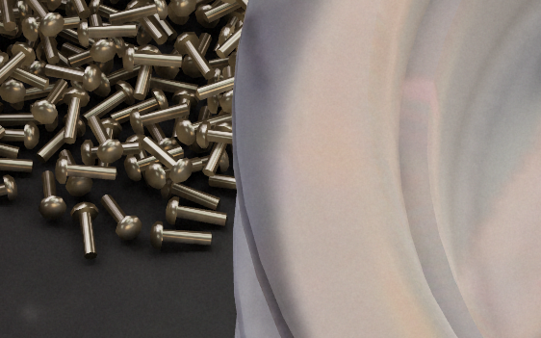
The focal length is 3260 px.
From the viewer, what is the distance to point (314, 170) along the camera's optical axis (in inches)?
13.06

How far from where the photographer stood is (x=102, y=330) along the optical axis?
0.57 meters

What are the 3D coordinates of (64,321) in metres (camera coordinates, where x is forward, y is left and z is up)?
(0.573, 0.036, -0.027)

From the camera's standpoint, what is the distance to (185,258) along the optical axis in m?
0.58

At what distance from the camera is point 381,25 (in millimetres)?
348

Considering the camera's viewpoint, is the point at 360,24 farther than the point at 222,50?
No

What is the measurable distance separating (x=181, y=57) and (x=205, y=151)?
1.9cm

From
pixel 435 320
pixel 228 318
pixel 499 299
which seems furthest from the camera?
pixel 228 318

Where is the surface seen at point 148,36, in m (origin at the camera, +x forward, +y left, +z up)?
(0.617, 0.023, 0.025)

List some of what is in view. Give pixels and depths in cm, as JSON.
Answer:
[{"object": "heaped screw", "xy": [80, 214], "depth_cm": 58.5}]

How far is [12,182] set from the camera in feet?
1.94

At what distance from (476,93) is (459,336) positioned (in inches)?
1.83

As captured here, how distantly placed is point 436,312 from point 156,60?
11.38 inches

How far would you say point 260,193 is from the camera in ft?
1.08

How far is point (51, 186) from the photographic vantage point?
591 mm

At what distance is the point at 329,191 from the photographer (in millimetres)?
330

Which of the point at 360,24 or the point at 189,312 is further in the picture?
the point at 189,312

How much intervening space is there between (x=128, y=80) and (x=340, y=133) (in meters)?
0.28
